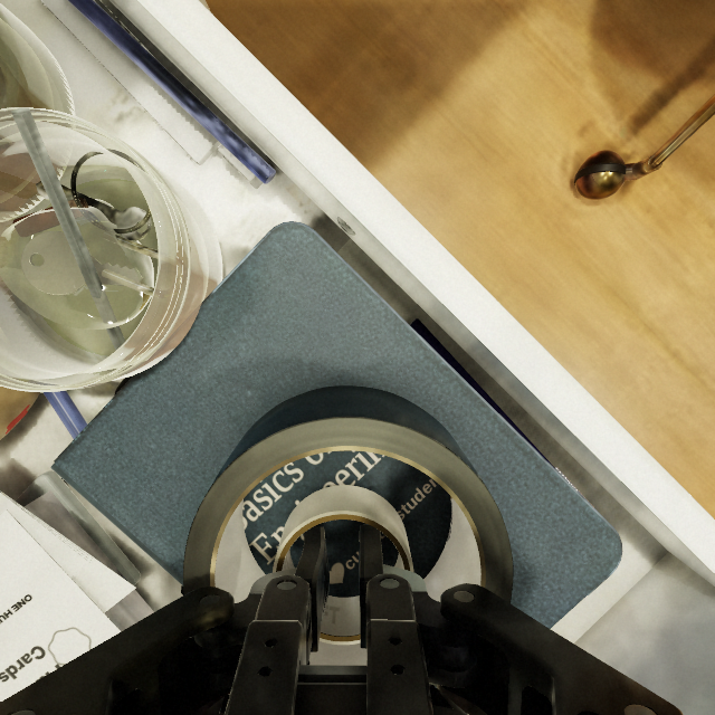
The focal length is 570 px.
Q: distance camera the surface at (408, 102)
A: 70.0 centimeters
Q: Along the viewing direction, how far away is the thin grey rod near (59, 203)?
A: 17.5 centimeters
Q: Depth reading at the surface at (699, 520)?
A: 18.3 centimeters
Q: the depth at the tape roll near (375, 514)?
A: 18.0 centimeters
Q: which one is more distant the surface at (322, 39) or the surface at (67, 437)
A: the surface at (322, 39)
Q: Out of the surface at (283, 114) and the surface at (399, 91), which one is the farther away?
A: the surface at (399, 91)
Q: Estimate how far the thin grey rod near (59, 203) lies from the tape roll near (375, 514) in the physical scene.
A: 13.7 centimeters
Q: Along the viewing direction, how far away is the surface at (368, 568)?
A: 16.3 centimeters
